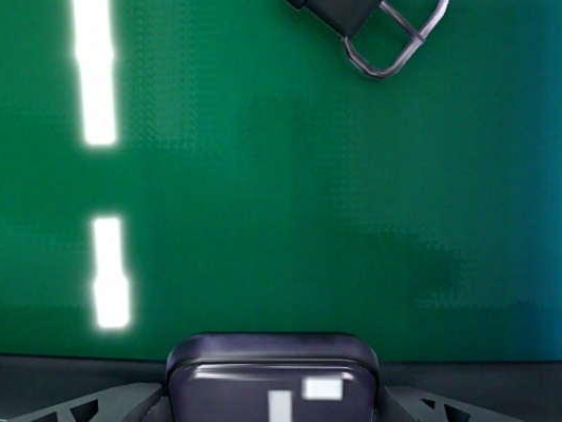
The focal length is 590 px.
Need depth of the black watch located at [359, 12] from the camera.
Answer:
12.0 centimeters from the camera.
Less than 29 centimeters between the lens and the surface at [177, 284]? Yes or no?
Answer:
yes
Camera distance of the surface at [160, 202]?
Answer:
The camera is 13.4 centimeters from the surface at [160, 202].
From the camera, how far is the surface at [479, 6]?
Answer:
The depth is 12.8 centimeters.
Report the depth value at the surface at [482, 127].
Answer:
Roughly 13.1 centimeters from the viewpoint.
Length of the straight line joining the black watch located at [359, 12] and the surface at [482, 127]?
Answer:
It comes to 3.8 centimeters.
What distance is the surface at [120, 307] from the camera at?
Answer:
It's 13.7 centimeters away.
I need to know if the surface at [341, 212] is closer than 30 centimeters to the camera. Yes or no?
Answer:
yes
